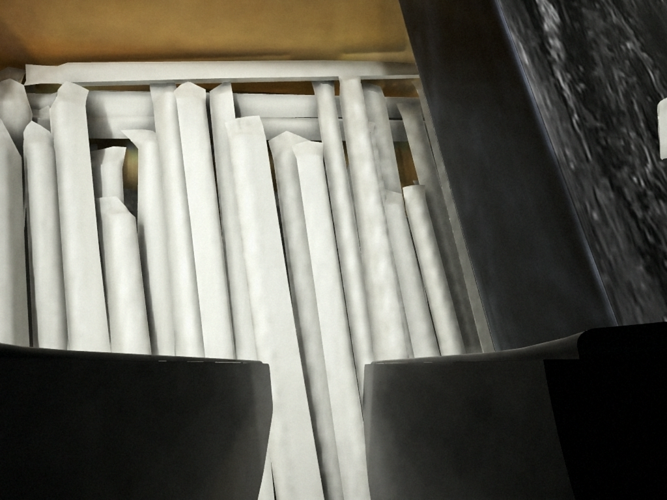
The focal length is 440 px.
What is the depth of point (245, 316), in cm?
19.1
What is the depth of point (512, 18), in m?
0.117
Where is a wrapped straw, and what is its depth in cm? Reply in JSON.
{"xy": [277, 312], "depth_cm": 18.7}
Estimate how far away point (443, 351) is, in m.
0.198
